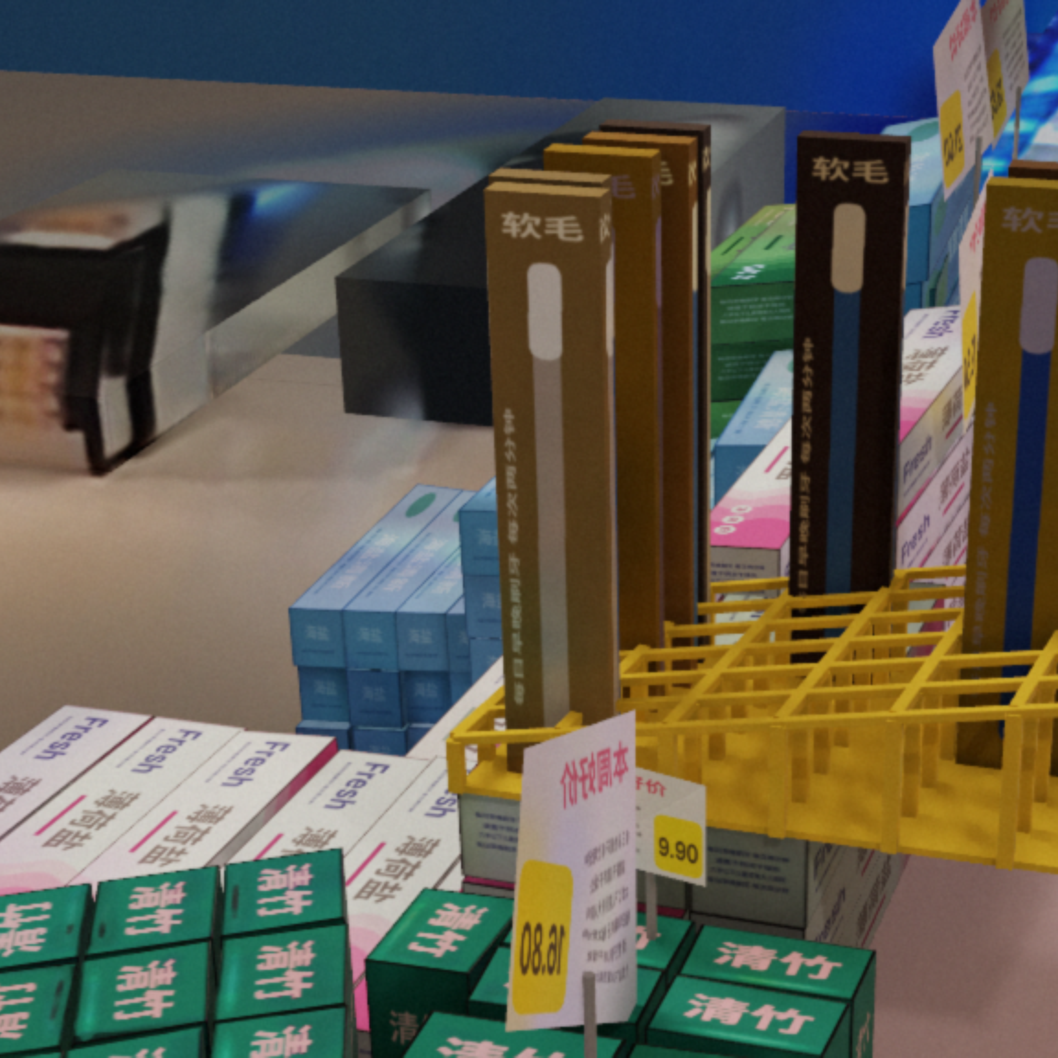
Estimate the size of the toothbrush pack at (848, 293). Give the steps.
Real span: about 19.0 cm
Edge pixels: (838, 593), (854, 132)
Span in the image = sqrt((854 - 838)^2 + (593 - 132)^2) = 461 px
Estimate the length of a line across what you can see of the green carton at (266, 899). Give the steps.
Real span: about 4.6 cm
Edge pixels: (222, 906), (345, 889)
Span in the image = sqrt((345 - 222)^2 + (906 - 889)^2) = 124 px
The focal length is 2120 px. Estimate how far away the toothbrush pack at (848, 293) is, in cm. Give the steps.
Distance from the camera = focal length * real span / span in the image = 2120 * 19.0 / 461 = 87.4 cm
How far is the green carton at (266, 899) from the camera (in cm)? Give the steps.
Distance from the camera = focal length * real span / span in the image = 2120 * 4.6 / 124 = 78.6 cm
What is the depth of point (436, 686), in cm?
146.1
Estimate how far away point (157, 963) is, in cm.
77.0
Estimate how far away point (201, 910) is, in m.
0.80
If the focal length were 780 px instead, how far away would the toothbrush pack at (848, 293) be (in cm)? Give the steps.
Distance from the camera = focal length * real span / span in the image = 780 * 19.0 / 461 = 32.1 cm
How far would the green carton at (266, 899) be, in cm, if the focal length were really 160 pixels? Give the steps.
Distance from the camera = focal length * real span / span in the image = 160 * 4.6 / 124 = 5.9 cm
